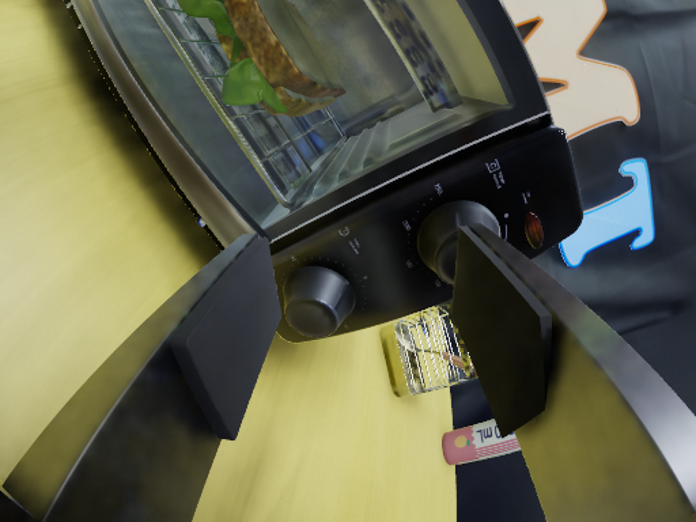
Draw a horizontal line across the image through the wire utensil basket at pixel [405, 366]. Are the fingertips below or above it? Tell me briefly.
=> In the image, the fingertips are above the wire utensil basket at pixel [405, 366].
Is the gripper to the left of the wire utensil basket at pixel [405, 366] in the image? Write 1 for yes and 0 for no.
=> 1
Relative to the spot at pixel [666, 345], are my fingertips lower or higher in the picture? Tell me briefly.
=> In the picture, the fingertips appear higher than the spot at pixel [666, 345].
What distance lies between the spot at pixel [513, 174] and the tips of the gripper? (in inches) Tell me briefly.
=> My estimate: 3.1 inches.
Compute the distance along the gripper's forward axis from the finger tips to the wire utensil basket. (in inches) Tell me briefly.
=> 9.8 inches or so.
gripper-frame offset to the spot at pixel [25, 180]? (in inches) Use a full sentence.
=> Go 6.2 inches to the left, 1.4 inches up and 0.7 inches forward.
